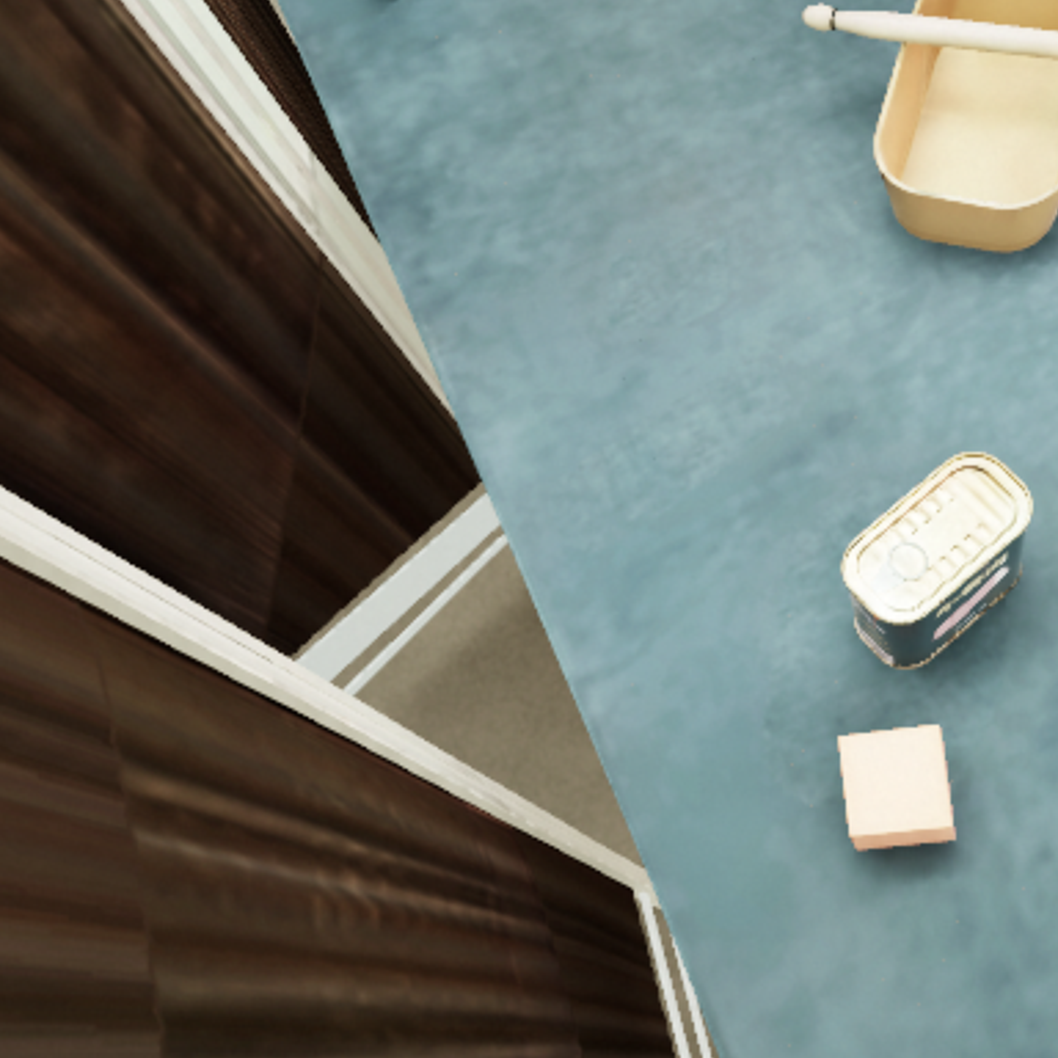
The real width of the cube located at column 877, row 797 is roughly 5.0cm.
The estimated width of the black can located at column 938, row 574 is 11.9cm.
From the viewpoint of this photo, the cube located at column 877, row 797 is 66.3cm away.
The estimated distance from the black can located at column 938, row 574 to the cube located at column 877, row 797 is 11.3cm.
